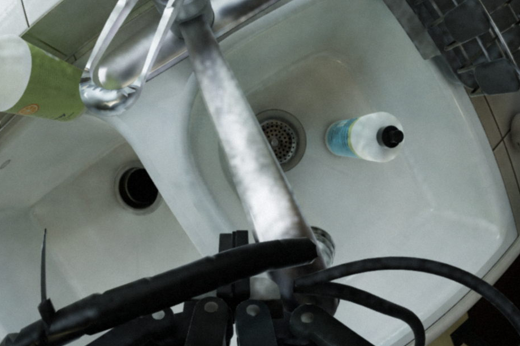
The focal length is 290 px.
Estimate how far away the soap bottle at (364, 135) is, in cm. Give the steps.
Physical span ≈ 5.5 cm
Opposite edges: (364, 115), (364, 159)
Span in pixels = 159 − 115 = 44 px
Depth = focal length × physical span / span in pixels = 290 × 5.5 / 44 = 36.2 cm
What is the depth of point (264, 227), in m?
0.127
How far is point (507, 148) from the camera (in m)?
0.305
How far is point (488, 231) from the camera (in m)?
0.323
